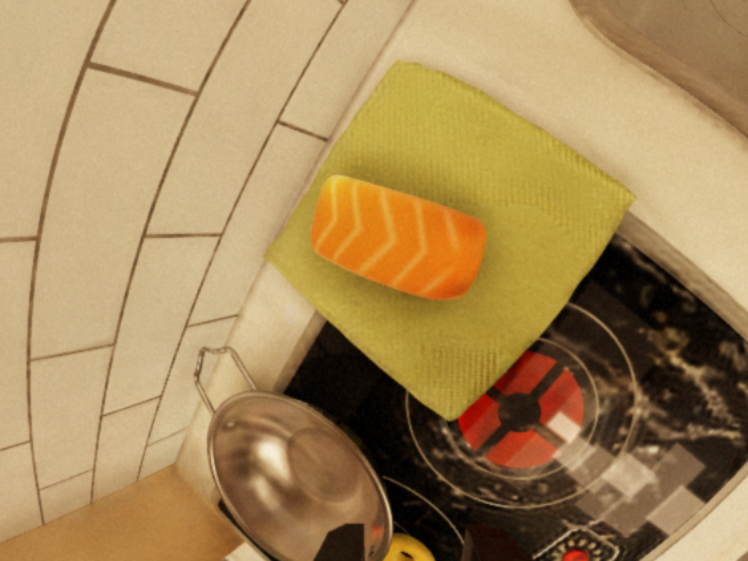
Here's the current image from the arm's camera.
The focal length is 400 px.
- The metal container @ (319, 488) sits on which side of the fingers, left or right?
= left
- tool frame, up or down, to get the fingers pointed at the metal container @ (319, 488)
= down
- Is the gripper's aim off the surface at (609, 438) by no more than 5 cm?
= No.
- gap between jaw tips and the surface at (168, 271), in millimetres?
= 132
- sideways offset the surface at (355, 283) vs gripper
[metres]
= left: 0.021
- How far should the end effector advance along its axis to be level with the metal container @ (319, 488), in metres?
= 0.063
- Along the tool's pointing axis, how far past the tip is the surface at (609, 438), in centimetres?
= 1.0
